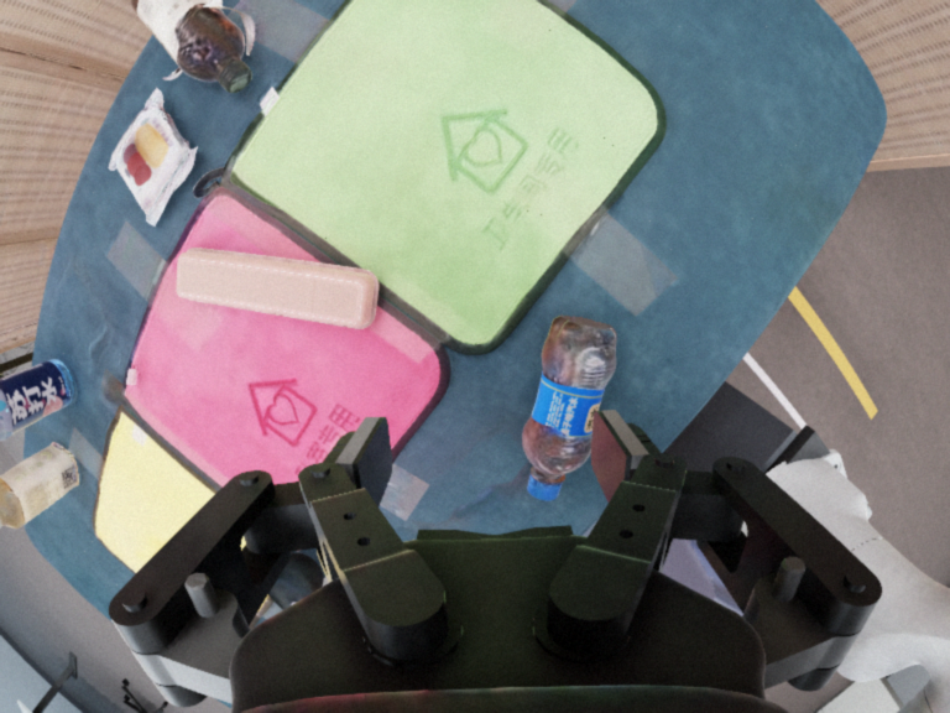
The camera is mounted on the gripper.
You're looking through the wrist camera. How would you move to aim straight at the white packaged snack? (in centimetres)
left 33.3 cm and up 17.6 cm

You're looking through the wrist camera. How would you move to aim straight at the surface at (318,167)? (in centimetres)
left 14.5 cm and up 13.7 cm

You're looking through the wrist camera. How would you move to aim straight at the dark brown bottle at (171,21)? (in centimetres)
left 28.0 cm and up 29.2 cm

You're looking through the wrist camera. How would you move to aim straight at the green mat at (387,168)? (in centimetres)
left 8.3 cm and up 13.1 cm

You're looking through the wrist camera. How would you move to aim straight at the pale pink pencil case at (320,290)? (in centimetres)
left 13.4 cm and up 3.2 cm

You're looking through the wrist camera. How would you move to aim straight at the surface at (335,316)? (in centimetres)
left 12.2 cm and up 1.1 cm

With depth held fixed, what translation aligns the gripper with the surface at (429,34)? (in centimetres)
left 4.9 cm and up 25.4 cm

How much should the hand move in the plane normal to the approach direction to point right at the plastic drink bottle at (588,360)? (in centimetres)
right 7.4 cm and down 1.7 cm

